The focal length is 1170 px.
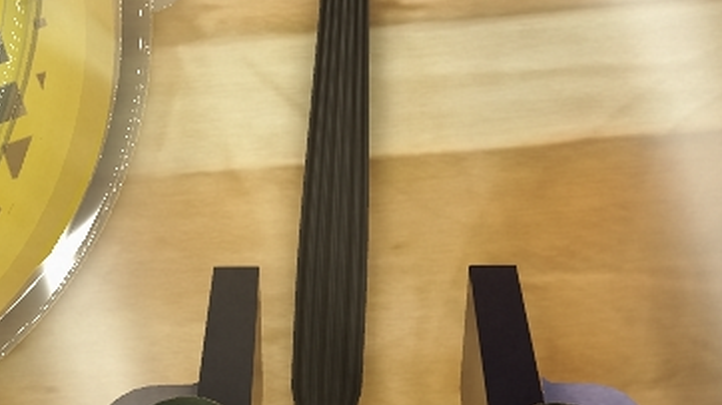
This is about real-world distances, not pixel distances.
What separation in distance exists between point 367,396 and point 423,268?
29mm

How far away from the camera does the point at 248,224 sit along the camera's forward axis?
0.239 metres

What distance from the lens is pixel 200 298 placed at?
238mm

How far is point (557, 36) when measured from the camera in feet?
0.801

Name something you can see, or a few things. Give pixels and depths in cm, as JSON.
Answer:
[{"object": "black spoon", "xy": [344, 142], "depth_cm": 23.6}]

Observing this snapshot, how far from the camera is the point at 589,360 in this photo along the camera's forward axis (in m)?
0.241

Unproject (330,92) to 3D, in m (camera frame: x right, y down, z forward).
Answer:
(-0.006, -0.022, 0.236)

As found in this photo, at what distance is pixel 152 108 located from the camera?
239 mm

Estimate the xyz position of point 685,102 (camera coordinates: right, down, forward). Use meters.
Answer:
(0.067, -0.020, 0.245)

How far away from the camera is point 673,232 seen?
24.3 cm

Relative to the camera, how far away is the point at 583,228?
24.2 cm

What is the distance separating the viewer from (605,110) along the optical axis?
0.244 metres

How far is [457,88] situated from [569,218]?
3.5 centimetres

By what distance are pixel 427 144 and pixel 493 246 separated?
0.98 inches

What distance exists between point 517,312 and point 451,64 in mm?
93
